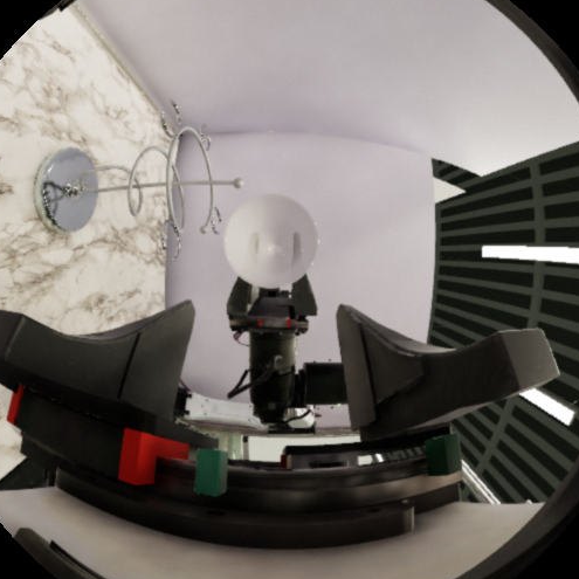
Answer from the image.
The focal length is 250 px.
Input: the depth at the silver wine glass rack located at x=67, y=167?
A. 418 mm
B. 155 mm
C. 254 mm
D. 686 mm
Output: C. 254 mm
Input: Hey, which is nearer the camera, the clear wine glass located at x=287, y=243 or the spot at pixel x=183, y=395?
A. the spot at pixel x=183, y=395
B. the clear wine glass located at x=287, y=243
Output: B. the clear wine glass located at x=287, y=243
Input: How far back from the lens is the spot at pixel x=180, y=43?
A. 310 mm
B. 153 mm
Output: A. 310 mm
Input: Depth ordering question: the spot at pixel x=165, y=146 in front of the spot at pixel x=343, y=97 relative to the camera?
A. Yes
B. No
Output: B. No
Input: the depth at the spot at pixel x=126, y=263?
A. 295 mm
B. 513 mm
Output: B. 513 mm
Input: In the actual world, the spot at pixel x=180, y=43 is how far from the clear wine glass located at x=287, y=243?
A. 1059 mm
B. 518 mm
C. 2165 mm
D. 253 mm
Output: B. 518 mm
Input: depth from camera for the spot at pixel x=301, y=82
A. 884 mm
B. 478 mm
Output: B. 478 mm
